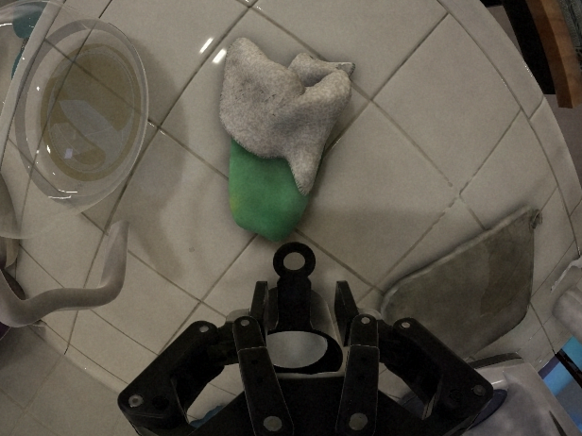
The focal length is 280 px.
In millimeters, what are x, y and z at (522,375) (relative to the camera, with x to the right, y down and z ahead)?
(330, 224, 250)

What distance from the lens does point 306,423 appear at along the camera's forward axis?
0.231ft

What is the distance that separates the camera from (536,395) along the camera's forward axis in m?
0.208

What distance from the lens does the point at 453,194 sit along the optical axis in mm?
209

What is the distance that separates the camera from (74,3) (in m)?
0.136

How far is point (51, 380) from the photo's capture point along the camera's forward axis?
223 mm

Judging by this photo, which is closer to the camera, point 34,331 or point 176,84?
point 176,84

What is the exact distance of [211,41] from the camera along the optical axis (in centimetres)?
16.4

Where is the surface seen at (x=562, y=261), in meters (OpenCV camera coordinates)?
(0.373, 0.061, 0.246)

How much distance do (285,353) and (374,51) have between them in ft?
0.838

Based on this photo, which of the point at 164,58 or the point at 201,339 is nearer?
the point at 201,339

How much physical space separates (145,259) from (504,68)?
1.201ft

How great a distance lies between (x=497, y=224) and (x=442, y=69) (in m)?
0.151

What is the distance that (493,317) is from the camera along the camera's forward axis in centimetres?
24.8

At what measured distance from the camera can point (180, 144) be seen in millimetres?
190

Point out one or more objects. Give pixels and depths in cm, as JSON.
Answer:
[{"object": "clear round container", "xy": [46, 58], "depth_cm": 7.1}]

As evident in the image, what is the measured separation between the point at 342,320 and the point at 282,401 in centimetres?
7.1

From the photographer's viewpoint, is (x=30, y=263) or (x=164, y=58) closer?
(x=164, y=58)
